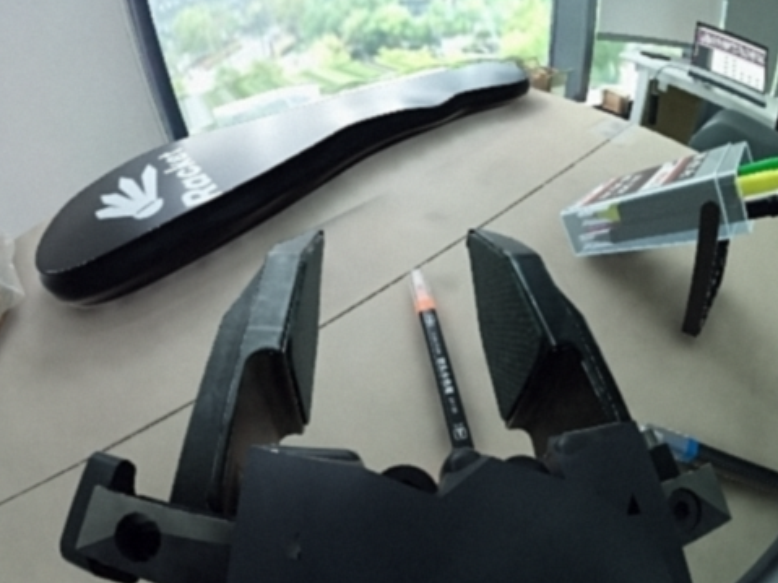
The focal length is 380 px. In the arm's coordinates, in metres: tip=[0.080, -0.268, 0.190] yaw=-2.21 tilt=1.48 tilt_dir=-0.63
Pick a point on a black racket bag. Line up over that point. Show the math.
Black racket bag: pixel (190, 187)
Where the gripper would land: (406, 410)
Gap right in the picture ~ -0.160 m
Gap up in the picture ~ 0.163 m
Picture right, in the arm's axes = (cos(yaw), sin(yaw)) = (cos(-2.21), sin(-2.21)) = (-0.597, -0.803)
Picture up, in the arm's axes = (-sin(yaw), cos(yaw)) = (0.803, -0.597)
Move = gap right * picture right + gap up * picture up = -0.160 * (-0.597, -0.803) + 0.163 * (0.803, -0.597) = (0.226, 0.031) m
New position = tip + move = (0.080, -0.268) + (0.226, 0.031) = (0.306, -0.237) m
Length of the move = sqrt(0.226**2 + 0.031**2) = 0.228 m
Lined up to begin with (within 0.02 m)? 0.228 >= 0.02, so no
